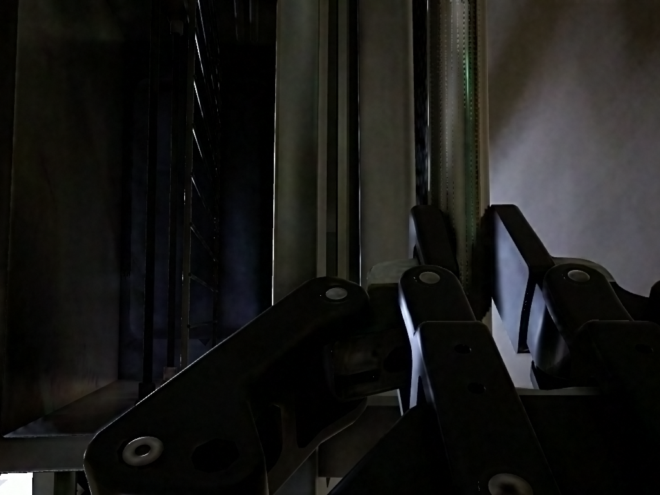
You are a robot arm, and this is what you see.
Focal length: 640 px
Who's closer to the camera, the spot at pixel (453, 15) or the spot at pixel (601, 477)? The spot at pixel (601, 477)
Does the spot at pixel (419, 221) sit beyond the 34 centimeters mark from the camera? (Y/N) N
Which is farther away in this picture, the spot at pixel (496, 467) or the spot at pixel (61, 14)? The spot at pixel (61, 14)
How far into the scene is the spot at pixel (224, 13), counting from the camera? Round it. About 56 centimeters
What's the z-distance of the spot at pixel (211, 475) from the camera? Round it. About 8 centimeters
